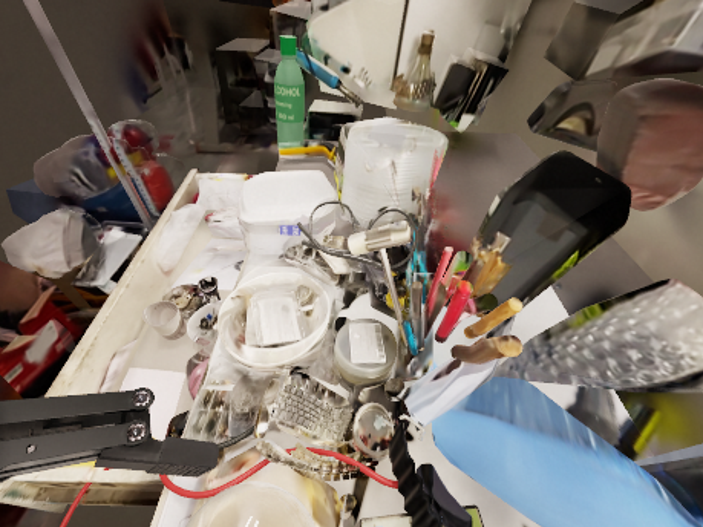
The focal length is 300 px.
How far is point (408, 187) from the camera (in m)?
0.381
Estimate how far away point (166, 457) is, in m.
0.094
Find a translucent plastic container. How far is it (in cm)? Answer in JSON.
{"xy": [372, 153], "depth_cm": 35.6}
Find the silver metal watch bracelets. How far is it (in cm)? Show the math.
Location: (305, 411)
Edge pixels: (302, 440), (310, 375)
Apparent span = √((310 - 302)² + (440 - 375)²) = 65 px
Actual span ≈ 5.3 cm
Depth = focal length · actual span / apparent span = 300 · 5.3 / 65 = 24.5 cm
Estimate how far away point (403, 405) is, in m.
0.265
